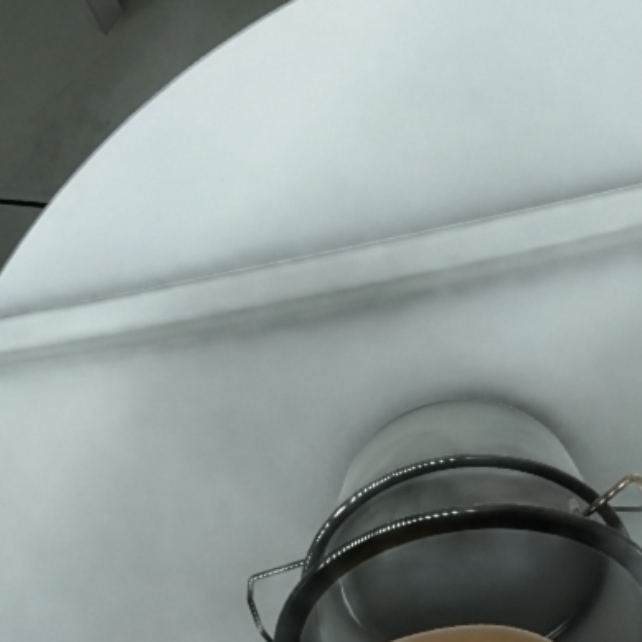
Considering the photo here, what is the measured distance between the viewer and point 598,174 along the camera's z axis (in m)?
0.21

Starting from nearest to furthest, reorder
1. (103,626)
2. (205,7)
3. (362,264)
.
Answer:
(362,264) → (103,626) → (205,7)

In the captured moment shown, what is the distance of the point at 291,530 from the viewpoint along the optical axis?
249 mm

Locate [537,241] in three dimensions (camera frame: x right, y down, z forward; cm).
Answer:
(6.6, -2.4, 19.2)

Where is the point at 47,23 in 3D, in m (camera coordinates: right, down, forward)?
(-0.494, -0.489, 0.991)

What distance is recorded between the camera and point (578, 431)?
22.5 centimetres

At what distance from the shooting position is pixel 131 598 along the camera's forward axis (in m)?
0.27

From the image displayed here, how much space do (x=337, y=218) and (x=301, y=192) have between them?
16 millimetres

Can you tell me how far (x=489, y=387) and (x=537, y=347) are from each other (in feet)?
0.07

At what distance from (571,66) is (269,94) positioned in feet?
0.36

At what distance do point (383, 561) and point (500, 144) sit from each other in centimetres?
14.6

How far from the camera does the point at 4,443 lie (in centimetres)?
26.7

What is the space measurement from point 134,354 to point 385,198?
11.2cm

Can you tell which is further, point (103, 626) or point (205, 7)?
point (205, 7)

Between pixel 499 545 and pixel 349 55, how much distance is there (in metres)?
0.17

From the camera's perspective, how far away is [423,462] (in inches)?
6.52

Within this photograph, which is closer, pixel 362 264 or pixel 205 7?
pixel 362 264

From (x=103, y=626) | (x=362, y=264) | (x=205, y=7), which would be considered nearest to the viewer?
(x=362, y=264)

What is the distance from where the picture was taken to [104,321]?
0.22 metres

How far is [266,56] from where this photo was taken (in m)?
0.23

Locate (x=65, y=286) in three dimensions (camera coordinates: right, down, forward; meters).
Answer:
(-0.104, -0.011, 0.254)

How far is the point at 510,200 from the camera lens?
0.724 feet
